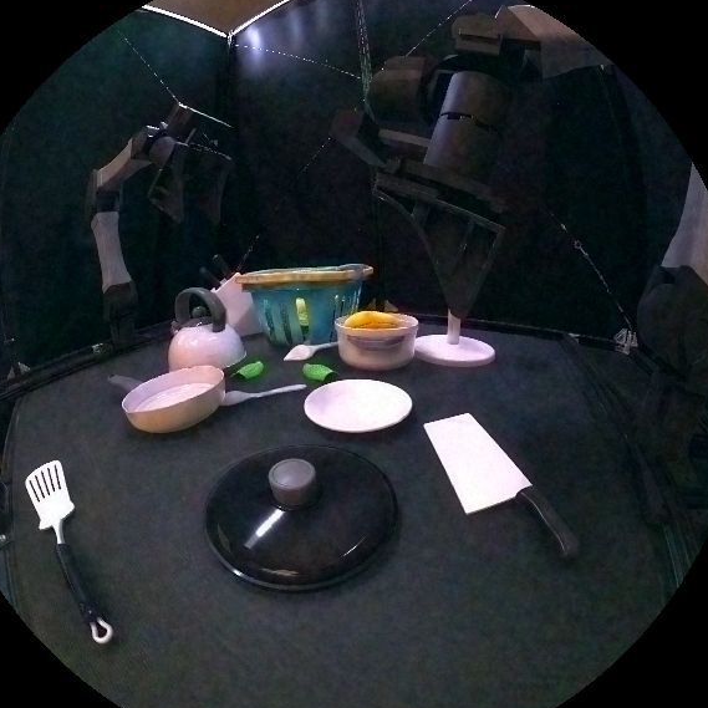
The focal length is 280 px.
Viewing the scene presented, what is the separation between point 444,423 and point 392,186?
7.66 inches

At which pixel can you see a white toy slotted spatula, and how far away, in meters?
(60, 500), 0.104 meters

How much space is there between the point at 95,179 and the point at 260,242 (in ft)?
1.770

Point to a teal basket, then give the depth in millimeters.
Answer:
(317, 310), 408 millimeters

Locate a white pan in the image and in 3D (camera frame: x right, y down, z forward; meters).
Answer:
[157,396], at (-0.231, 0.049, 0.271)

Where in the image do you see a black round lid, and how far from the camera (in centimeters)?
(283, 500), 13.2 centimeters

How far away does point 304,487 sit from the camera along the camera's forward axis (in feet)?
0.430

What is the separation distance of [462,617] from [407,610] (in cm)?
2.6

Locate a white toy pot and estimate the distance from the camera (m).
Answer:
(385,352), 0.342 m

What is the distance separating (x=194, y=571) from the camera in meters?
0.097

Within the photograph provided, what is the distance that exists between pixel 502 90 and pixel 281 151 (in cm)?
75.8

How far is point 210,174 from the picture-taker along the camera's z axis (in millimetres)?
365

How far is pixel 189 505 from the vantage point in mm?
141

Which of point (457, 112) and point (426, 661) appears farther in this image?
point (457, 112)

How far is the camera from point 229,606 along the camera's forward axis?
0.271 ft

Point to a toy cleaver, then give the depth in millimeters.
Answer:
(472,462), 178 millimeters

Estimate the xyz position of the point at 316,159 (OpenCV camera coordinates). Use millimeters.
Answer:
(-95, -534, 640)

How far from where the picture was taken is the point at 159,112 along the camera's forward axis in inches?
20.12

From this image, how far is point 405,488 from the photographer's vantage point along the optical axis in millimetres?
166

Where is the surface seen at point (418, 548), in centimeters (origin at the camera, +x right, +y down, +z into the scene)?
(3.6, 10.2, 12.1)

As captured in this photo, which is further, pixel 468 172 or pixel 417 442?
pixel 417 442

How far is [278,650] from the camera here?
0.215ft

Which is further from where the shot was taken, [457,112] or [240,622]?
[457,112]
